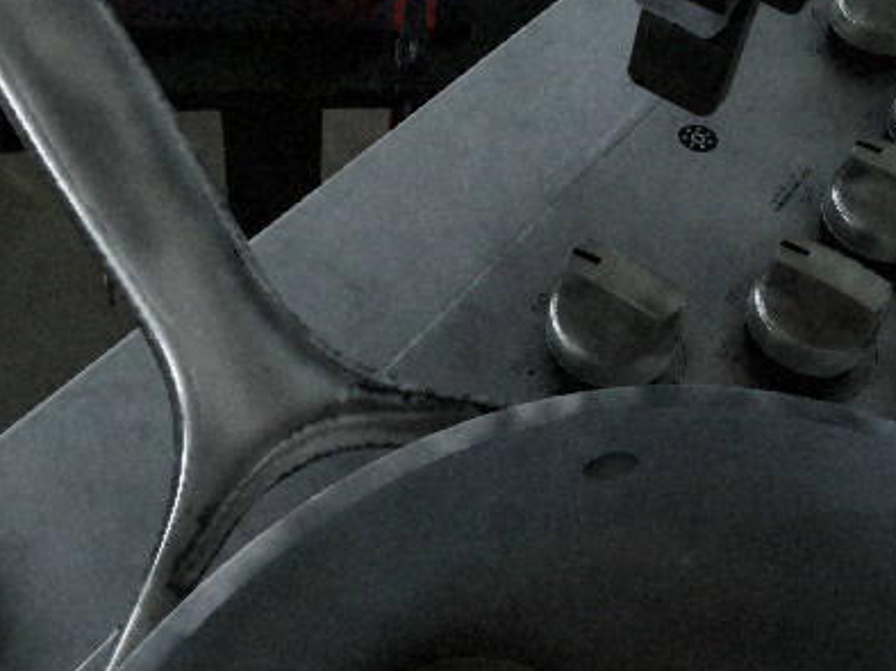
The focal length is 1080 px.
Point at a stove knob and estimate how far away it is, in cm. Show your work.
Location: (596, 328)
Opposite edges: (552, 292), (675, 353)
Size in the image = √((675 - 552)² + (353 - 292)²) = 137 px
Physical size ≈ 4.3 cm
Distance = focal length · physical size / size in the image = 1080 · 4.3 / 137 = 33.9 cm
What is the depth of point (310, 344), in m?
0.18
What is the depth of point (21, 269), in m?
1.40
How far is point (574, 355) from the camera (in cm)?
33.1
